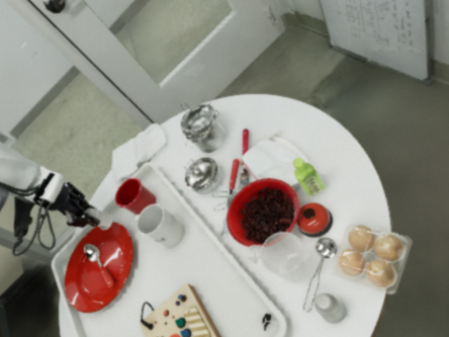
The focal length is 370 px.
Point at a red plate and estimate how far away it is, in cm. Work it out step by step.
Pixel: (111, 243)
Edge pixels: (77, 310), (120, 224)
Apparent size = sqrt((120 - 77)^2 + (310 - 224)^2) = 96 px
Actual size ≈ 25.5 cm
Depth = focal length * actual size / apparent size = 370 * 25.5 / 96 = 98.3 cm
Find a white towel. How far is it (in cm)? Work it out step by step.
Pixel: (151, 138)
Edge pixels: (112, 170), (164, 134)
Apparent size = sqrt((164 - 112)^2 + (170 - 134)^2) = 63 px
Actual size ≈ 21.1 cm
Depth = focal length * actual size / apparent size = 370 * 21.1 / 63 = 123.9 cm
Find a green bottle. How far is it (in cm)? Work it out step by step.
Pixel: (309, 184)
Edge pixels: (298, 181), (315, 170)
Apparent size = sqrt((315 - 298)^2 + (181 - 170)^2) = 20 px
Actual size ≈ 3.9 cm
Depth = focal length * actual size / apparent size = 370 * 3.9 / 20 = 72.2 cm
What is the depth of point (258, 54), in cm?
220.4
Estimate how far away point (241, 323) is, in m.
0.74
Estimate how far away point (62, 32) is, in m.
1.66
